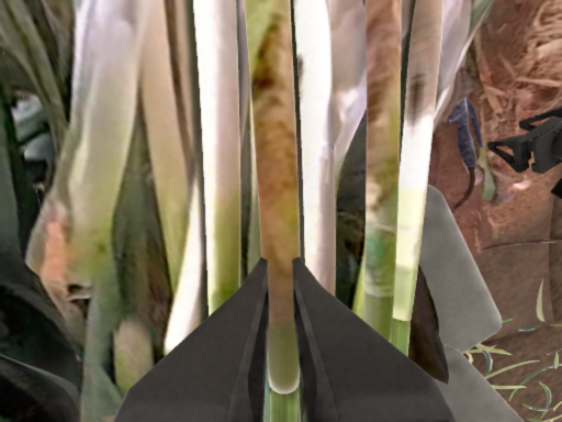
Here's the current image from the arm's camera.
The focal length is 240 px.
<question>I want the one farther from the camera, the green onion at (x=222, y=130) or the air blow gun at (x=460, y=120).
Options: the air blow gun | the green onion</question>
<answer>the air blow gun</answer>
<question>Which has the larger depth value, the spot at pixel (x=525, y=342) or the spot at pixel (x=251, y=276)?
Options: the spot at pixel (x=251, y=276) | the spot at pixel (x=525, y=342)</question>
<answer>the spot at pixel (x=525, y=342)</answer>
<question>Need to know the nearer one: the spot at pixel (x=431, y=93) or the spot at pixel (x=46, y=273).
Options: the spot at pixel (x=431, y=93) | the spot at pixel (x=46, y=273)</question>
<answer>the spot at pixel (x=46, y=273)</answer>
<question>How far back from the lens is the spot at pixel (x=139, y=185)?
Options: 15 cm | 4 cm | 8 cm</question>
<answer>15 cm</answer>
